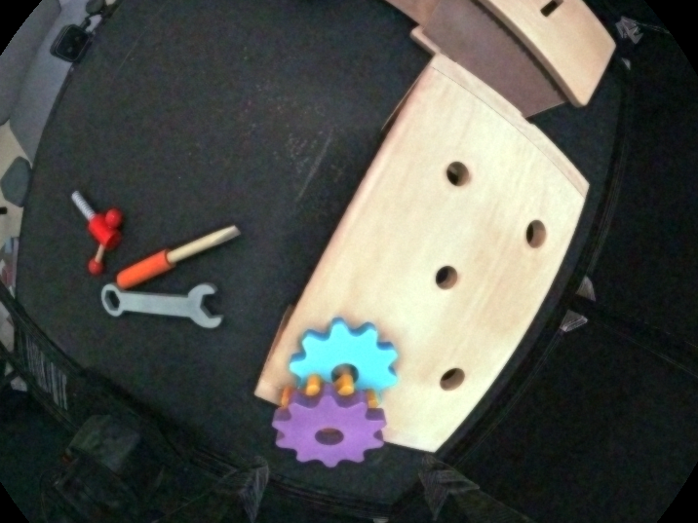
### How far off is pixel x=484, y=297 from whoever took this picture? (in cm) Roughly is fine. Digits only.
13

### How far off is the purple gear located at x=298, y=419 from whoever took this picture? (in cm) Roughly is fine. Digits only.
11

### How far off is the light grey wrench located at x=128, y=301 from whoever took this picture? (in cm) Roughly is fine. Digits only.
23

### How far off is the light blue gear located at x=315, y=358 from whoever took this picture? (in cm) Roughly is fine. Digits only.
12

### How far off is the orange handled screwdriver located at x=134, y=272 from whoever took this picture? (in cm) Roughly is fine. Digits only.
22

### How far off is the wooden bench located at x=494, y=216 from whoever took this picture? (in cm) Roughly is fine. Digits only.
13

